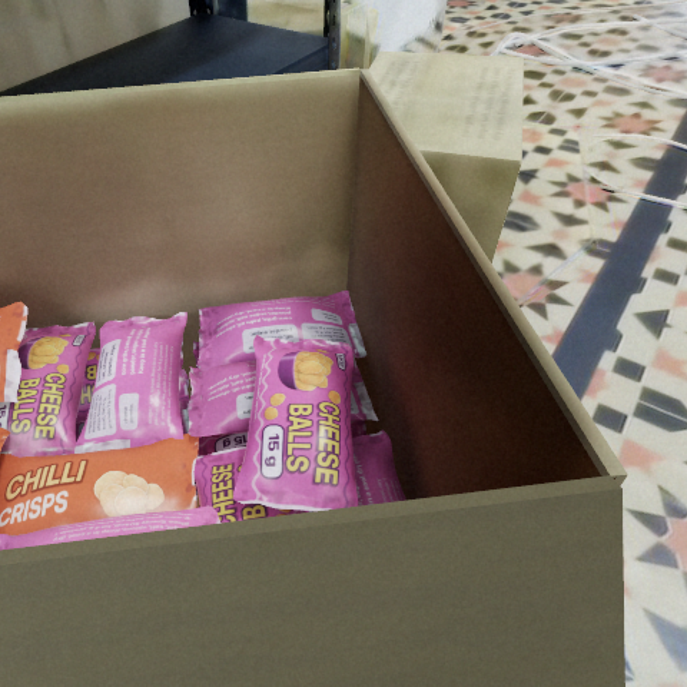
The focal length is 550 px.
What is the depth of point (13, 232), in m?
0.413
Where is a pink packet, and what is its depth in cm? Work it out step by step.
Location: (296, 477)
Edges: (249, 420), (350, 427)
Span in pixels = sqrt((350 - 249)**2 + (427 - 420)**2) = 101 px
True span ~ 6.4 cm
Depth = focal length * true span / span in pixels = 550 * 6.4 / 101 = 34.9 cm
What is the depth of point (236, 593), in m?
0.139
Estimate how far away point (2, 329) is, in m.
0.423
